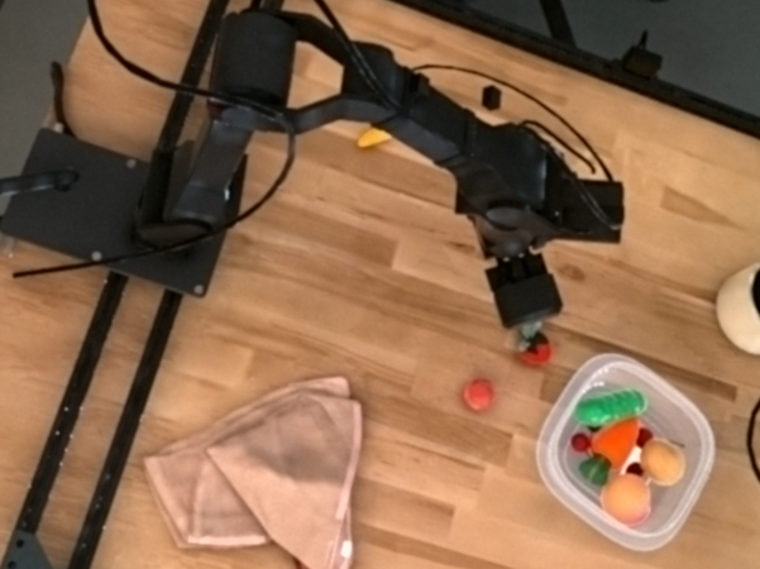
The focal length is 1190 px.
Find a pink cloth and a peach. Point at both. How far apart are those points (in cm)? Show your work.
Pink cloth: at (201, 497), depth ≈ 113.8 cm
Peach: at (624, 496), depth ≈ 121.9 cm
Gap in the image plane ≈ 42.1 cm
Depth gap = 121.9 − 113.8 = 8.1 cm
Total distance = √(gap in the image plane² + depth gap²) = √(42.1² + 8.1²) = 42.9 cm
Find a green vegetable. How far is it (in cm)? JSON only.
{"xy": [627, 407], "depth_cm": 125.5}
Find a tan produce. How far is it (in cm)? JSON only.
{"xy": [660, 468], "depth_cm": 124.8}
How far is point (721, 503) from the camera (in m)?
1.305
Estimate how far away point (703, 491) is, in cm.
130.4
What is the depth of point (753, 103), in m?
2.442
